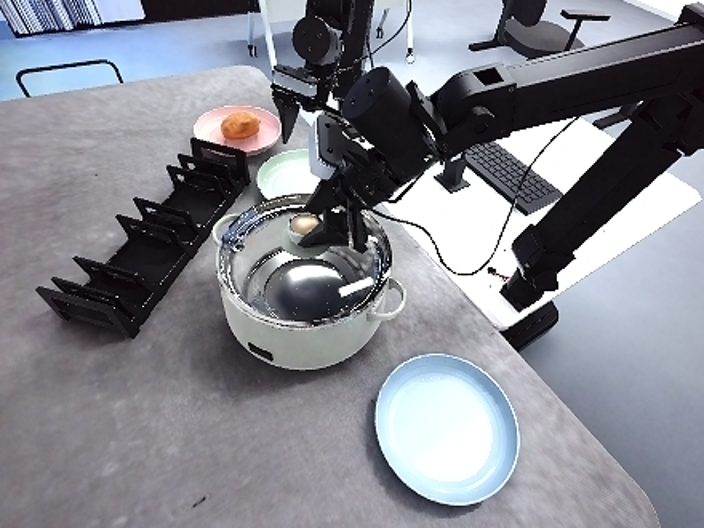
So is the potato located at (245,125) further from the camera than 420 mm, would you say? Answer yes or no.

Yes.

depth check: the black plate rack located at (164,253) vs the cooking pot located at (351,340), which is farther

The black plate rack.

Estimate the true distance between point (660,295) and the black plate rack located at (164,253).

2008 mm.

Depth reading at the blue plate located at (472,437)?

531 mm.

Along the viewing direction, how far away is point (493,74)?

378 mm.

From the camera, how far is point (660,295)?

1690 mm.

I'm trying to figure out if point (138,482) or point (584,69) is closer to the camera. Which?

Point (584,69).

